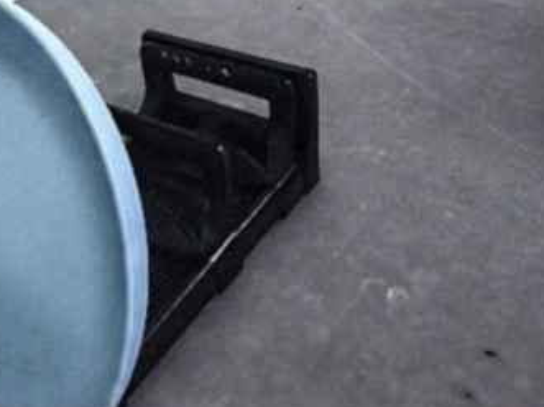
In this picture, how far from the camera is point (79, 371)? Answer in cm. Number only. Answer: 26.1
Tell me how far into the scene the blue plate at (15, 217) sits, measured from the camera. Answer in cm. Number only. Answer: 26.3
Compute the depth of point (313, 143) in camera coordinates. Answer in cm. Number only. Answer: 38.4
